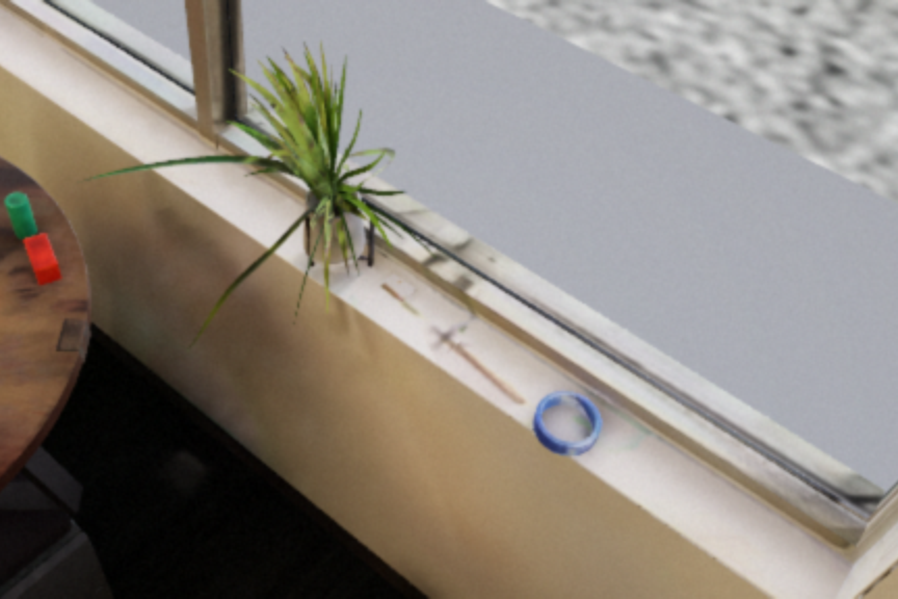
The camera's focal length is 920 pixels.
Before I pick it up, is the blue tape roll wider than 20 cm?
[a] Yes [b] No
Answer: [b]
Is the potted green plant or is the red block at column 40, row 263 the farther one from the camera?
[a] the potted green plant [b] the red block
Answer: [a]
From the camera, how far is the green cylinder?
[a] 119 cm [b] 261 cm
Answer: [a]
